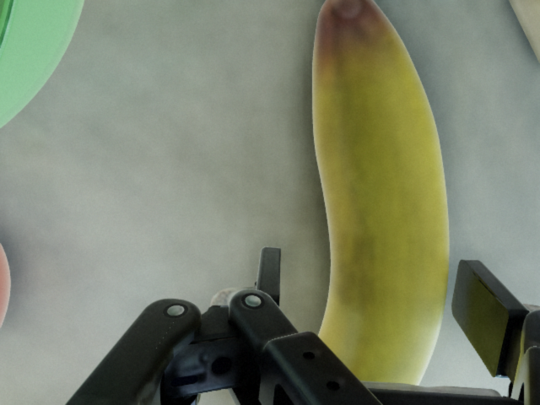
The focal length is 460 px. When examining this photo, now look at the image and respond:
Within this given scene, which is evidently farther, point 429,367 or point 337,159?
point 429,367

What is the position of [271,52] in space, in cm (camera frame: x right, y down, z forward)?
(0.0, -5.2, 15.9)

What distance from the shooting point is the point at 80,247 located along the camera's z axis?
184mm

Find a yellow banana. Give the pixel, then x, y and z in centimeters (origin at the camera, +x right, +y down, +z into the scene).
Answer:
[392,142], at (3.4, -1.7, 12.7)

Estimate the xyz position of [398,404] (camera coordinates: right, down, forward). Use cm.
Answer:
(2.5, 3.9, 8.9)

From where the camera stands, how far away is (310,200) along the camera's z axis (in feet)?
0.57

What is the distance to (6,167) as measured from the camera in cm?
17.6

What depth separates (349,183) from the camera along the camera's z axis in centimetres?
13.4

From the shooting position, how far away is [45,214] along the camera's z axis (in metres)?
0.18

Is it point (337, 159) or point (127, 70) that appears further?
point (127, 70)

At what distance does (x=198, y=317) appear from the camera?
11.2 centimetres

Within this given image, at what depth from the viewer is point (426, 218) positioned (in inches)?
5.26

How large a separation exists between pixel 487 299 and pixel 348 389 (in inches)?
2.98

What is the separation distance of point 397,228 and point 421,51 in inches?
2.56

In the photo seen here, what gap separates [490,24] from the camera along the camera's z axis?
0.505 ft

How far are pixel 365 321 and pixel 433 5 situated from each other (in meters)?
0.11

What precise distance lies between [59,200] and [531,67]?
0.582 ft

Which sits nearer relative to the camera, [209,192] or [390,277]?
[390,277]
